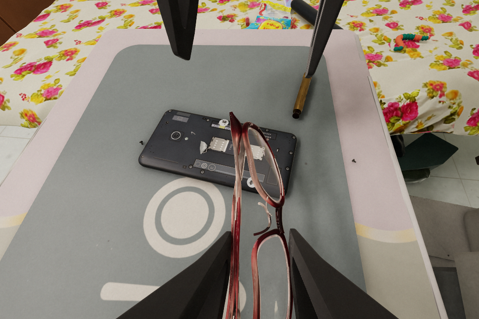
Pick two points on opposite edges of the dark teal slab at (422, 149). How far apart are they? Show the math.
Actual size ~ 13.5 cm
Edges: (415, 139), (435, 167)
Size in pixels = sqrt((435 - 415)**2 + (167 - 139)**2) = 34 px
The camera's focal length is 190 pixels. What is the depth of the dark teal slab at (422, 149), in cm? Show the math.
Depth = focal length * actual size / size in pixels = 190 * 13.5 / 34 = 75.4 cm
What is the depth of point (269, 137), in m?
0.20
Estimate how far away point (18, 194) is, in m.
0.19
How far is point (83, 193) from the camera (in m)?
0.19
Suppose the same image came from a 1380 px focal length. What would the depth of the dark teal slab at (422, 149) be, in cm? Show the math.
Depth = focal length * actual size / size in pixels = 1380 * 13.5 / 34 = 547.9 cm
